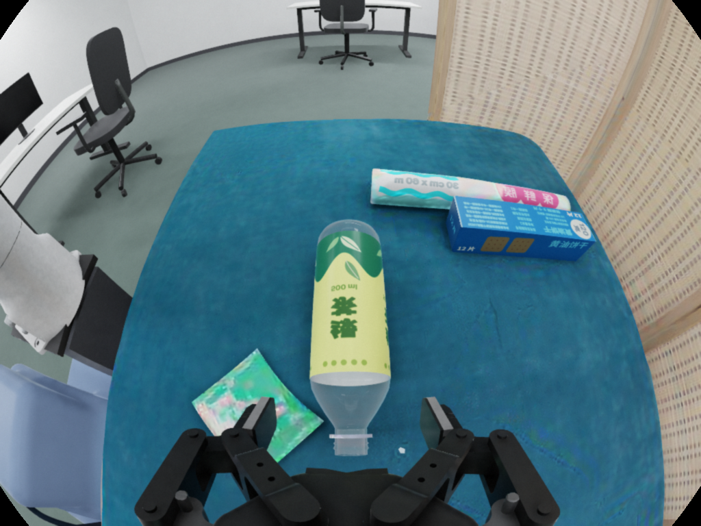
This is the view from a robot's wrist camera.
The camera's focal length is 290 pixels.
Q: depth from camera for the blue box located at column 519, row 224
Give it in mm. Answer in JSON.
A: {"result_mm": 297}
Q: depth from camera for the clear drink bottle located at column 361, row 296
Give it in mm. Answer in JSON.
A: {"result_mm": 231}
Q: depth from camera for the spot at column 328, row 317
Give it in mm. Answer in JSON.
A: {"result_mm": 224}
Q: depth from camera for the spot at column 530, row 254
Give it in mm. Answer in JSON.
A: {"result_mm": 323}
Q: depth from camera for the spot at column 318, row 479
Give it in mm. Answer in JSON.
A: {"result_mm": 82}
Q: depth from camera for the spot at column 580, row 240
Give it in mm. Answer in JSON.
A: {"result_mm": 287}
